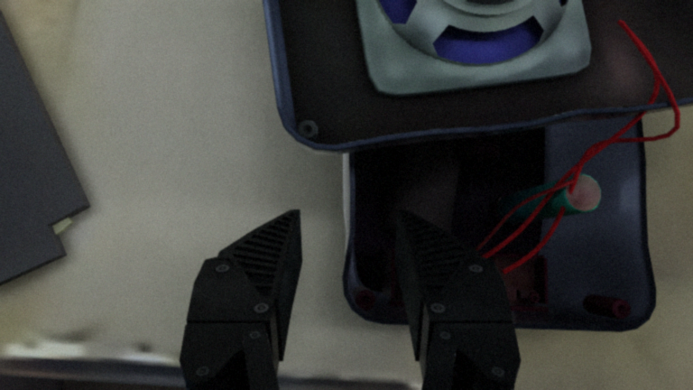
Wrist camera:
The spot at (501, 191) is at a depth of 28 cm.
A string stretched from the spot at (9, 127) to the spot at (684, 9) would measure 37 cm.
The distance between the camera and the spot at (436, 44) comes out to 18 cm.
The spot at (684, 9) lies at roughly 20 cm from the camera.
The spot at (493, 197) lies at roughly 28 cm from the camera.
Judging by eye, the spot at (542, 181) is 28 cm from the camera.
